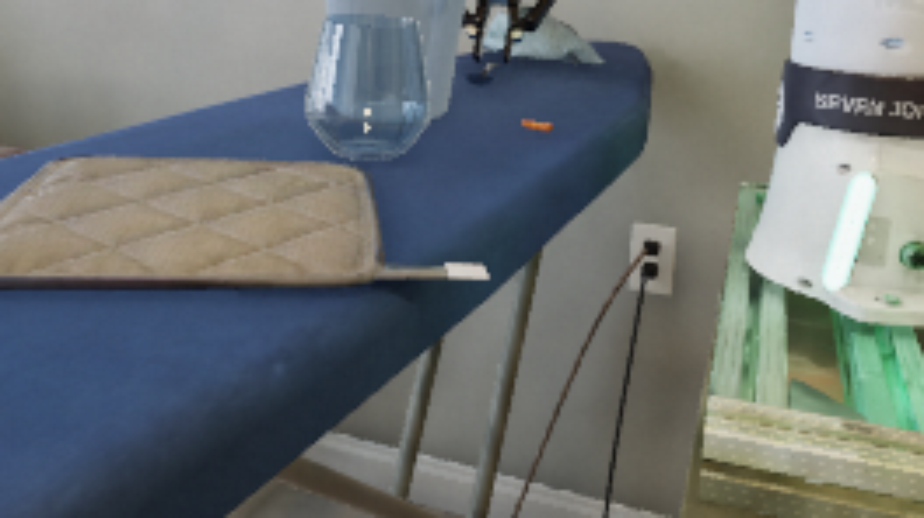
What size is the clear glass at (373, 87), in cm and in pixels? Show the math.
Real span ≈ 8.8 cm
Edge pixels: (308, 87), (430, 87)
Span in the image = 430 - 308 = 122 px
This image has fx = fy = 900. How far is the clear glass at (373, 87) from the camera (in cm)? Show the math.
Depth = focal length * real span / span in the image = 900 * 8.8 / 122 = 64.9 cm
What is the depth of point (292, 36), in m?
1.654
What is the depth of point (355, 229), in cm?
51.0
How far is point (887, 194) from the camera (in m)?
0.539
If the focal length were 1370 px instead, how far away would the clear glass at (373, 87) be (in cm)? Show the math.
Depth = focal length * real span / span in the image = 1370 * 8.8 / 122 = 98.8 cm
